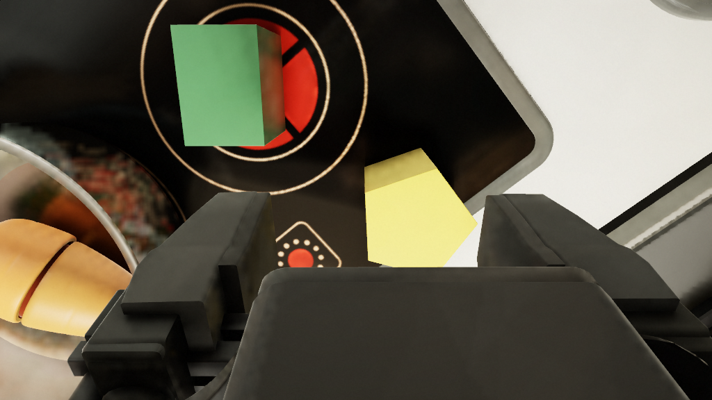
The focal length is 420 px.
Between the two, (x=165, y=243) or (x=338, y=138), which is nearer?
(x=165, y=243)

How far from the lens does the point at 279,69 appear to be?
15.8 cm

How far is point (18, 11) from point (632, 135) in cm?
25.0

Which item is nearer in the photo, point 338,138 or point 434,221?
point 434,221

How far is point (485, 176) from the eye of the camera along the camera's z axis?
177 millimetres

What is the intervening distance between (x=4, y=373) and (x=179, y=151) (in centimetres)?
12.3

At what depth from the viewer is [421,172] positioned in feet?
0.45

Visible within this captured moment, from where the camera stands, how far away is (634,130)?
6.84 inches

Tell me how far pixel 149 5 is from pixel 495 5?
0.13 m

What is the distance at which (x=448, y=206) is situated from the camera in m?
0.14

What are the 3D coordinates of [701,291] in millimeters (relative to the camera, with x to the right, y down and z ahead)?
(269, 71, 325)

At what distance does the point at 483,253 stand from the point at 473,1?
10.9 centimetres

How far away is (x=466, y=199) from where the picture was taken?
0.18 meters

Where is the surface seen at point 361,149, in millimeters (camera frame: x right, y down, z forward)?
(2, -21, 174)

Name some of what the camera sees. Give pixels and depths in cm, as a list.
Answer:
- yellow block (399,198): 13.9 cm
- green block (248,85): 13.0 cm

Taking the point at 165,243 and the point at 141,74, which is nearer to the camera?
the point at 165,243

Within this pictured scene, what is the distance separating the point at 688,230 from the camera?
12.23 inches

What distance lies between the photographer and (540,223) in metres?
0.08
